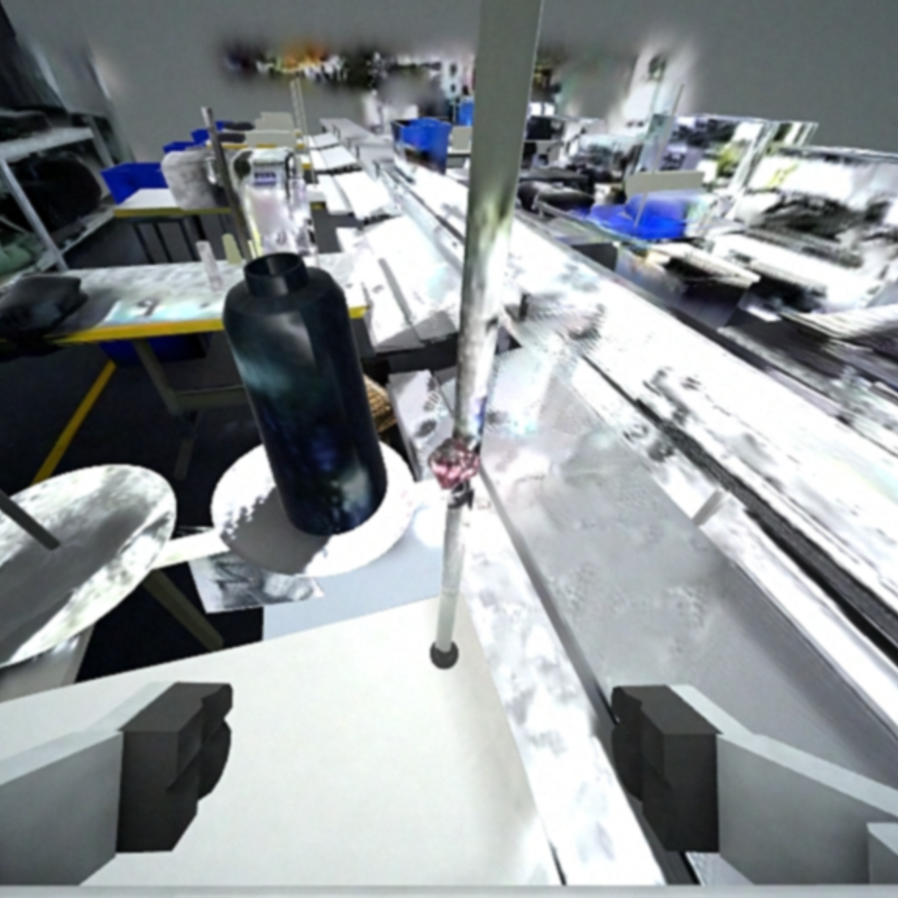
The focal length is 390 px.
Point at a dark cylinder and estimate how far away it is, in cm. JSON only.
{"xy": [332, 415], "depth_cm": 17.5}
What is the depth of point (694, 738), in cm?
6.1
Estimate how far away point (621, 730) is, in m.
0.076
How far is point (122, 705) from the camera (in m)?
0.066
